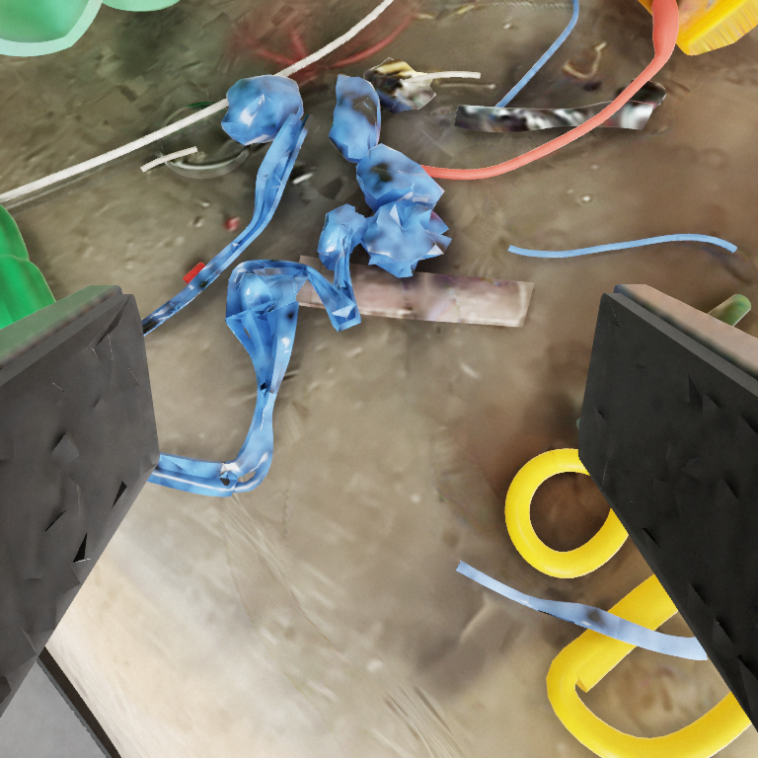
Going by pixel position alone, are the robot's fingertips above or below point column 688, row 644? Above.
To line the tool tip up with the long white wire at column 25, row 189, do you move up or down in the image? Up.
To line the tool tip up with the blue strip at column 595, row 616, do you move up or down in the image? Down.
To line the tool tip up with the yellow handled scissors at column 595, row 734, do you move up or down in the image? Down.
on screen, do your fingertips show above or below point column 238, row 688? Above.
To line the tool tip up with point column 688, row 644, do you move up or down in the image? Down.
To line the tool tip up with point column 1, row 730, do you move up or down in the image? Down.
